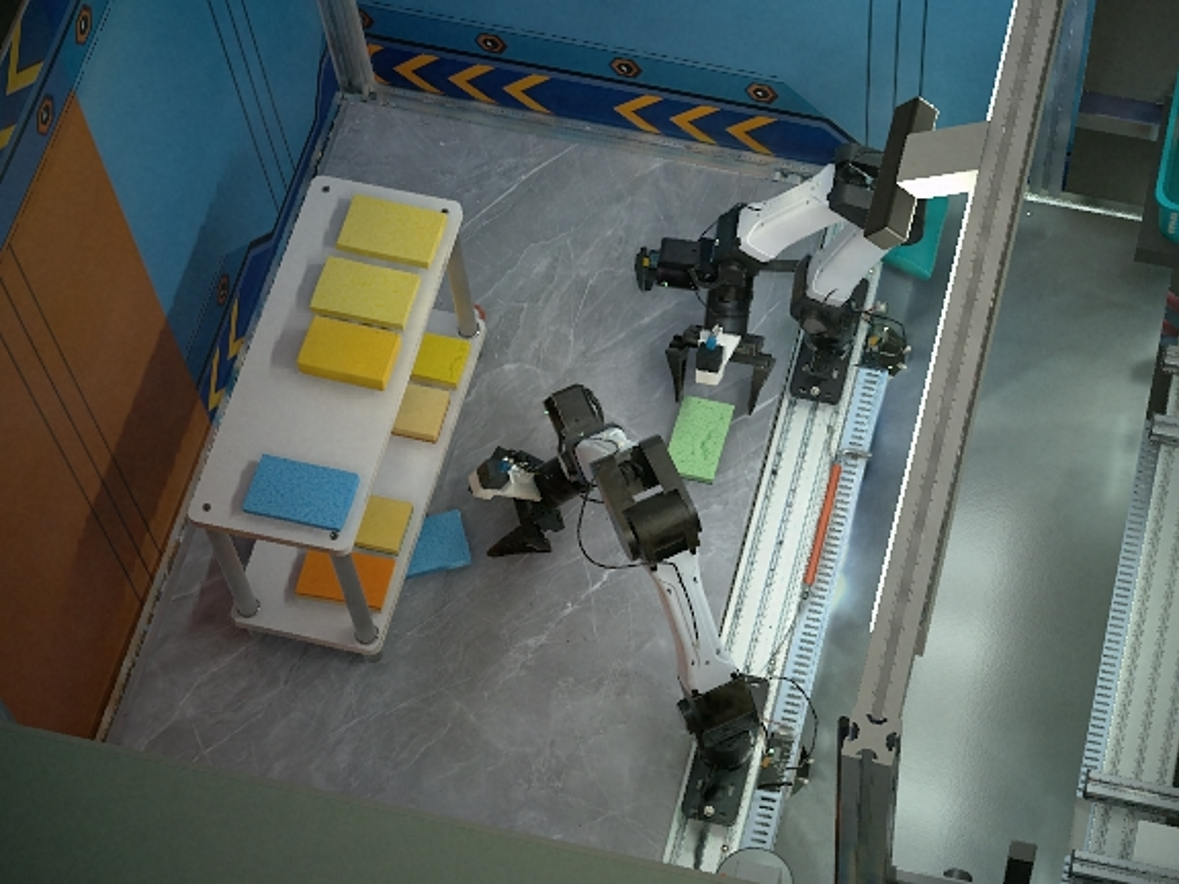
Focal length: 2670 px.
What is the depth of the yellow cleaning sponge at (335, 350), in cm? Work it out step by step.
Physical size: about 11.5 cm
Opposite edges: (303, 343), (394, 363)
Size in pixels = sqrt((394 - 303)^2 + (363 - 343)^2) = 93 px
Depth = focal length * physical size / size in pixels = 2670 * 11.5 / 93 = 330.2 cm
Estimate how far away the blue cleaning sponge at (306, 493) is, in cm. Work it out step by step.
Physical size: about 12.2 cm
Opposite edges: (252, 482), (351, 503)
Size in pixels = sqrt((351 - 252)^2 + (503 - 482)^2) = 101 px
Depth = focal length * physical size / size in pixels = 2670 * 12.2 / 101 = 322.5 cm
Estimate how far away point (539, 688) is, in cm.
340.7
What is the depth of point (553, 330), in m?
3.658
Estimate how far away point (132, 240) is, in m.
3.207
